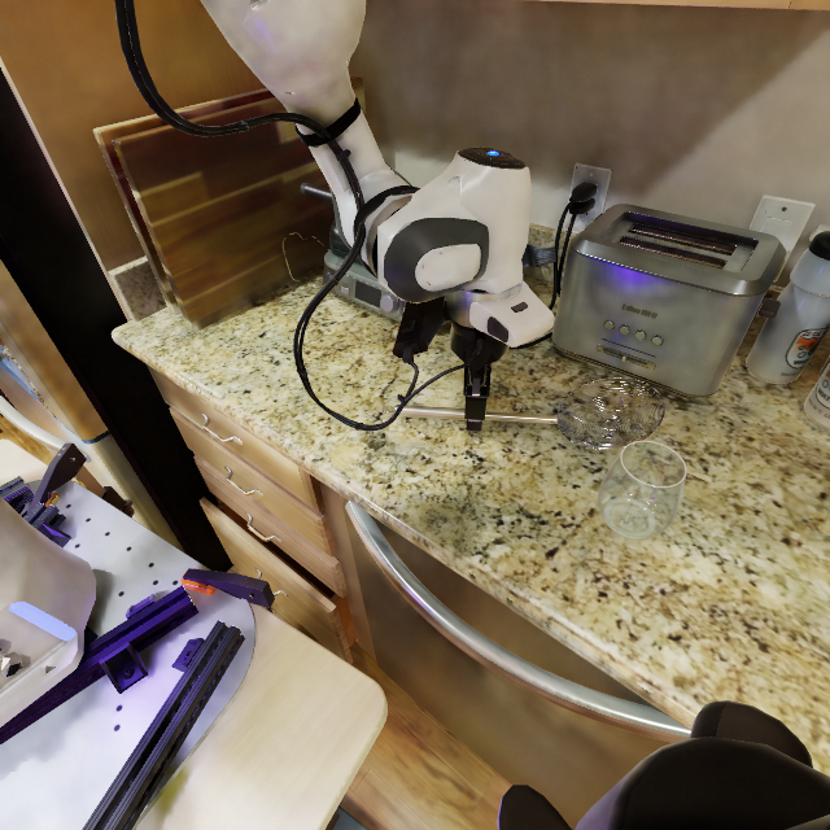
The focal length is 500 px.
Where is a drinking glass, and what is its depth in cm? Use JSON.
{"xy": [637, 506], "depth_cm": 53.3}
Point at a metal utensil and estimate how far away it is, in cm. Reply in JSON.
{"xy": [514, 418], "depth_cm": 71.9}
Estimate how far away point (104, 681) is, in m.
0.47
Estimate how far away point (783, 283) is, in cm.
79.1
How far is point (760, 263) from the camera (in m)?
0.65
